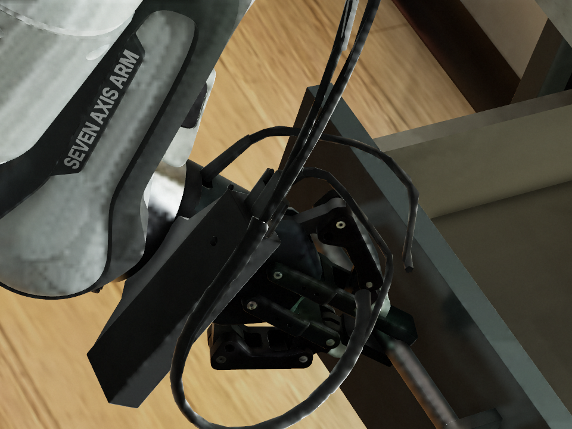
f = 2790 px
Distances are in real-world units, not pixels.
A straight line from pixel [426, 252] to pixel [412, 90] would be 1.4 m long.
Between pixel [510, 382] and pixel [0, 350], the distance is 1.1 m.
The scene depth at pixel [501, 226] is 1.8 m.
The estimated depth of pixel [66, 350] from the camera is 2.6 m.
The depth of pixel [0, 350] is 2.6 m.
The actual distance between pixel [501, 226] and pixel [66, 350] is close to 0.9 m.
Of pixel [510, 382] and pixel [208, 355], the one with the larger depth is pixel [208, 355].
